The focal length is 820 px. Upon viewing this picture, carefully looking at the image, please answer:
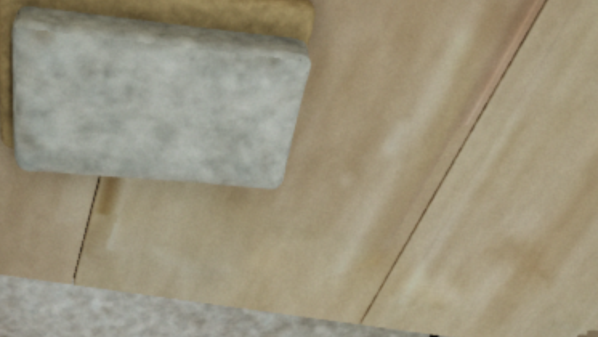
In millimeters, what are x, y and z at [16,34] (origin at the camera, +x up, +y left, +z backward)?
(45, 96, -284)

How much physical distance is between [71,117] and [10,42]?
0.111ft

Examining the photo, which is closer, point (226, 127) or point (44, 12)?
point (44, 12)

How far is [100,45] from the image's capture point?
289mm

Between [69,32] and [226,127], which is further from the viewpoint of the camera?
[226,127]

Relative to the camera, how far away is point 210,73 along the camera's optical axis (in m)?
0.302

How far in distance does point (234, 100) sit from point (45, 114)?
0.227 feet

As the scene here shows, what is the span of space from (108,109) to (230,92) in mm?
45

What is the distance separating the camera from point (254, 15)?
0.306 metres

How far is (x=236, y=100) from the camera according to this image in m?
0.310

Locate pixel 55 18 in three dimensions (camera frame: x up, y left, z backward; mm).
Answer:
(52, 85, -290)

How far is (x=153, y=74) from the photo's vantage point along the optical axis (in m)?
0.299

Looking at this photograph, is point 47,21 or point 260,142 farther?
point 260,142

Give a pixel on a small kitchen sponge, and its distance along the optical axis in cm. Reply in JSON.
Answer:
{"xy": [61, 47], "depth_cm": 28.8}

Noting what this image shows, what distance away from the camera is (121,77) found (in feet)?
0.978

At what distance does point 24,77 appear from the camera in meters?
0.293

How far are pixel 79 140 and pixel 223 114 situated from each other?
55 millimetres

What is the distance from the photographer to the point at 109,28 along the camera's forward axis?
11.51 inches
